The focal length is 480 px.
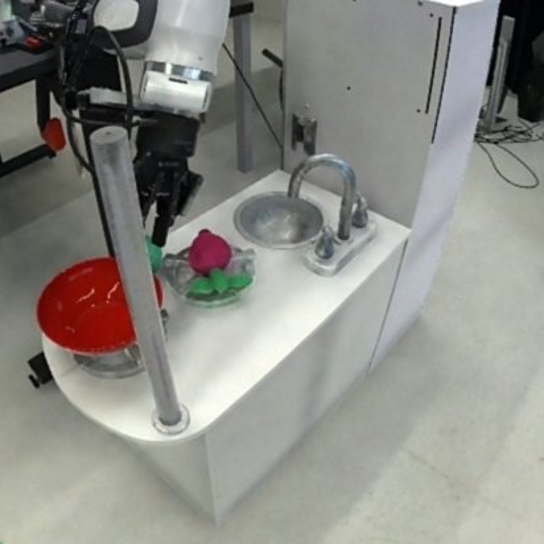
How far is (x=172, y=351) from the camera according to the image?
1.968 ft

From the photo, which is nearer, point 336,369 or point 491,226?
point 336,369

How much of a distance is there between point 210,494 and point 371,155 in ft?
1.991

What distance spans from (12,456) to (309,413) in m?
0.635

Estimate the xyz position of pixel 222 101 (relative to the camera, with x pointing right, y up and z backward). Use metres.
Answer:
(-0.237, 0.845, -2.253)

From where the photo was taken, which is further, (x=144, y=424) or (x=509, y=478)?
(x=509, y=478)

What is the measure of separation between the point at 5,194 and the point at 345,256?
145.6 cm

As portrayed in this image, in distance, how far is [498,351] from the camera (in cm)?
114.5

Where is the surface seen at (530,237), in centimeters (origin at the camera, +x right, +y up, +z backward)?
(89.5, 9.5, -149.4)

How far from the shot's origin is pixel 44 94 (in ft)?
2.182

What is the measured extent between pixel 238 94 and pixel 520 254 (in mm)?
1087

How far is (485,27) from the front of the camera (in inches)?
27.14

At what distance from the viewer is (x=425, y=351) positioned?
3.777ft

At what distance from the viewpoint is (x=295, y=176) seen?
677 millimetres

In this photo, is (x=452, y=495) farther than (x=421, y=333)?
No

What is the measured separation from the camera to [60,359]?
57.4 cm

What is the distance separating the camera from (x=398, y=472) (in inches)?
36.15

